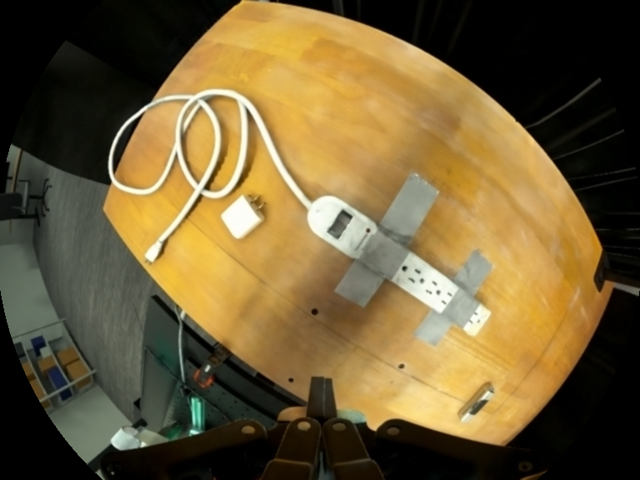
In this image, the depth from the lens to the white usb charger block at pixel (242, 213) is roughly 10.6 inches.
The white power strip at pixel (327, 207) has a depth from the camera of 10.1 inches.
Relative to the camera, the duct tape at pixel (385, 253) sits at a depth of 9.9 inches.
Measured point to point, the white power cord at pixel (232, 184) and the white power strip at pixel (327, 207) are 5.2 inches apart.
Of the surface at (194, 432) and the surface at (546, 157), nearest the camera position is the surface at (546, 157).
